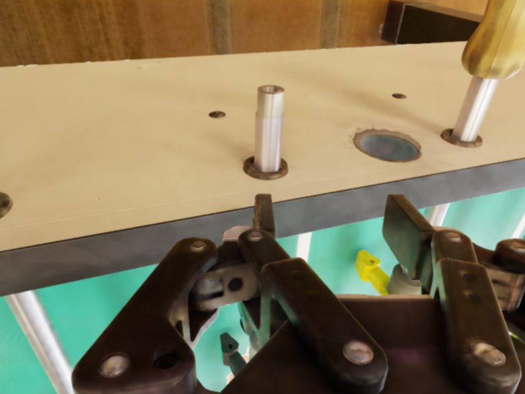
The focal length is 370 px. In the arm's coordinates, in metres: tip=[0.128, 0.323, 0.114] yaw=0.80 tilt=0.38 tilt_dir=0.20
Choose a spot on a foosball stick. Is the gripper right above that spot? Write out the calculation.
Foosball stick: pixel (268, 114)
Where the gripper would land: (281, 152)
Error right in the image: about -0.010 m
Error up in the image: about 0.026 m
Image right, in the arm's axes = (cos(yaw), sin(yaw)) = (cos(0.80), sin(0.80)) = (0.697, 0.717)
Image up, in the arm's axes = (-sin(yaw), cos(yaw)) = (-0.717, 0.697)
Move = error right * image right + error up * image up = -0.010 * (0.697, 0.717) + 0.026 * (-0.717, 0.697) = (-0.026, 0.011) m
Goal = tip + move = (0.128, 0.323) + (-0.026, 0.011) = (0.102, 0.334) m
Distance to move = sqrt((-0.026)^2 + 0.011^2) = 0.028 m
Lined up (within 0.02 m)? 0.028 >= 0.02, so no
